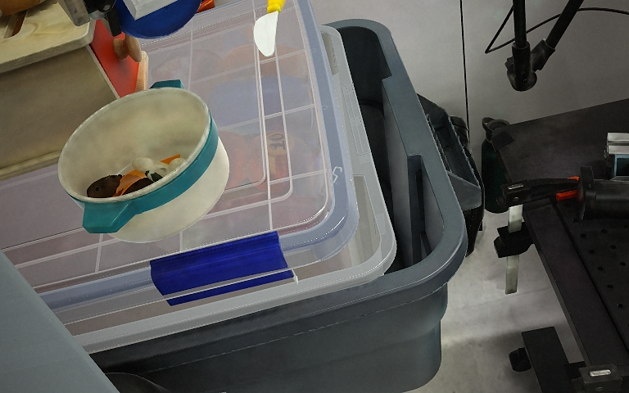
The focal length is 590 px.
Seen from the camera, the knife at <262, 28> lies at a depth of 24.8 inches.
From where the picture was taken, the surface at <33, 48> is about 19.1 inches away.
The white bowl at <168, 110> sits 20.1 inches from the camera.
